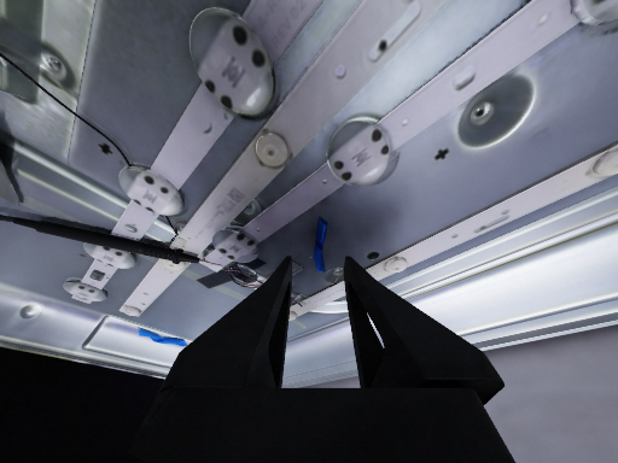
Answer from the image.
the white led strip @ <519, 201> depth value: 10.1 centimetres.
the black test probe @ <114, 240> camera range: 12.1 centimetres.
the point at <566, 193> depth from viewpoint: 9.7 centimetres.
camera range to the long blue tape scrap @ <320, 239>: 12.0 centimetres.
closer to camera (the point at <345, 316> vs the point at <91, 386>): The point at <345, 316>.
